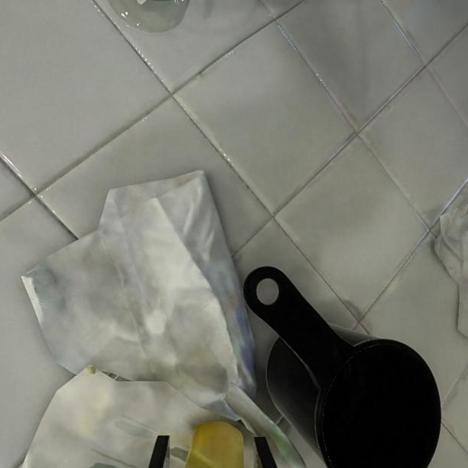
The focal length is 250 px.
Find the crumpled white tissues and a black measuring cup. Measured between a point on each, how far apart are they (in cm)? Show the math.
Crumpled white tissues: pixel (466, 241), depth ~ 23.0 cm
Black measuring cup: pixel (390, 440), depth ~ 14.8 cm
Difference in the image plane ~ 17.2 cm
Depth difference = 23.0 - 14.8 = 8.2 cm
Total distance = sqrt(difference in the image plane**2 + depth difference**2) = sqrt(17.2**2 + 8.2**2) = 19.1 cm
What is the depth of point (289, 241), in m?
0.192
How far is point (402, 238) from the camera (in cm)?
21.9
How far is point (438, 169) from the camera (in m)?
0.235
